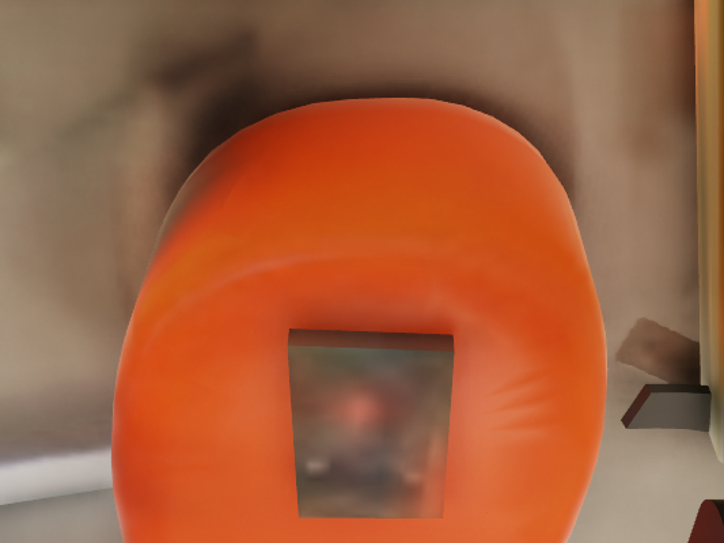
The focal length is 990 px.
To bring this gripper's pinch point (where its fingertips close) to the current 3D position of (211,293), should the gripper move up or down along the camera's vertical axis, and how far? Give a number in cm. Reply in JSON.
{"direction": "up", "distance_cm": 2.7}

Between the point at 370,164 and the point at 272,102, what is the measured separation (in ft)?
0.090

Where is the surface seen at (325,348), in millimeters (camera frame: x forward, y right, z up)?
(115, -4, -9)

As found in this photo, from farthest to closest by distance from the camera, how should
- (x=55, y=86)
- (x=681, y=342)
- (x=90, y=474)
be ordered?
(x=90, y=474)
(x=681, y=342)
(x=55, y=86)

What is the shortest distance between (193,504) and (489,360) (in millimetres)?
48

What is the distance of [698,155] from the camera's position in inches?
5.70

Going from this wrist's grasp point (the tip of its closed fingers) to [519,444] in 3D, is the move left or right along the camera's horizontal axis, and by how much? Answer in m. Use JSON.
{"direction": "right", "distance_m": 0.023}

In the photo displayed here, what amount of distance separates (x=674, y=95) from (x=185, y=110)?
70mm

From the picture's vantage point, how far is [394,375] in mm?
117

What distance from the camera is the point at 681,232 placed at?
0.509 ft

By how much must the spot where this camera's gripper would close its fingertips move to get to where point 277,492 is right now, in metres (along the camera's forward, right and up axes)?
(0.011, -0.009, -0.001)

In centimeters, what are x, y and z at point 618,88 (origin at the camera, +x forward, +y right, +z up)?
(14.0, 3.6, 2.6)

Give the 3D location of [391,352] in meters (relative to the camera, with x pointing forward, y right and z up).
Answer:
(0.115, 0.003, -0.009)

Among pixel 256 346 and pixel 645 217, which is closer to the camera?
pixel 256 346

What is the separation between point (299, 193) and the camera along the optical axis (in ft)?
0.386

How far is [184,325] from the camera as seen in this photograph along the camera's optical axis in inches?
4.66

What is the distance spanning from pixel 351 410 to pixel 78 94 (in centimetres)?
6.2

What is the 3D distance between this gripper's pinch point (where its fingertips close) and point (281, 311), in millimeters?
27

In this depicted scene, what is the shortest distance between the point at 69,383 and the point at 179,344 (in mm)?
66

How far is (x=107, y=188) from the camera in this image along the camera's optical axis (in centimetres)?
15.2

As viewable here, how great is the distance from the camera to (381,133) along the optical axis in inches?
5.01

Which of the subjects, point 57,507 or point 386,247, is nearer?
point 386,247

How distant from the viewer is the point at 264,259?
0.114 m

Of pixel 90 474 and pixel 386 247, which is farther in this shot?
pixel 90 474

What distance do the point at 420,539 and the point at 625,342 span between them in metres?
0.053

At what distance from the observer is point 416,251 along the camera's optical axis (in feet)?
0.368

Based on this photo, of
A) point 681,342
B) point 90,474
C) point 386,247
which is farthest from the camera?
point 90,474
